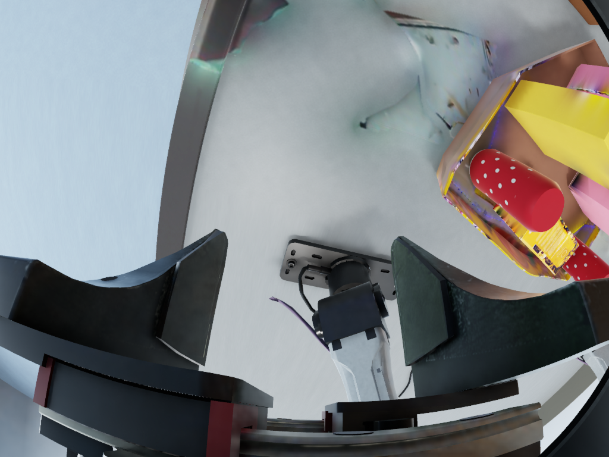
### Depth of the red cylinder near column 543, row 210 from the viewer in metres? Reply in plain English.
The red cylinder near column 543, row 210 lies at roughly 0.222 metres from the camera.

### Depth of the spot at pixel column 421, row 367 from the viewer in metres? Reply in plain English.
The spot at pixel column 421, row 367 lies at roughly 0.107 metres from the camera.

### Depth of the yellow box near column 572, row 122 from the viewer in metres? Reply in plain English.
The yellow box near column 572, row 122 lies at roughly 0.189 metres from the camera.

